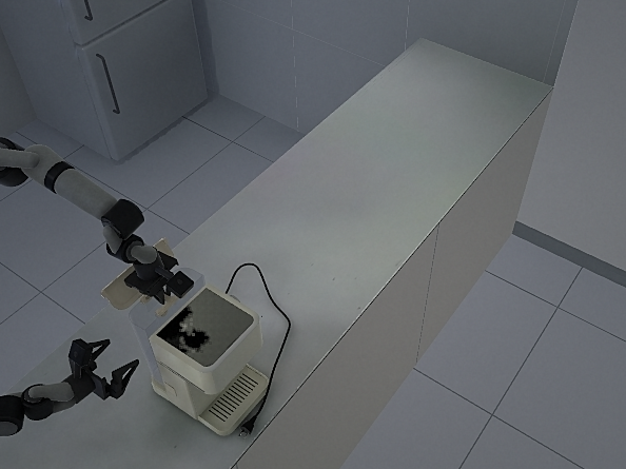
Find the distance between the black power cord at (250, 427) and the camera. Measure in feet. Roughly 5.2 feet
Depth reading at the cream drink machine at (209, 392)? Measure in feet. Roughly 4.7 feet
how far between the cream drink machine at (209, 392) and the surface at (478, 112)
Measure in feet. Roughly 4.8 feet
Report the point-to-point distance between the surface at (530, 73) and the black power cord at (250, 427). Measure in feet. Roughly 5.6 feet
As seen in the photo, which lies farther from the camera: the surface at (44, 325) or the surface at (87, 339)? The surface at (44, 325)
Does the camera see the surface at (103, 45) from a shorter distance than the surface at (530, 73)? Write 1 for yes and 0 for no. 0
quick check: the surface at (478, 112) or the surface at (301, 18) closer to cam? The surface at (478, 112)
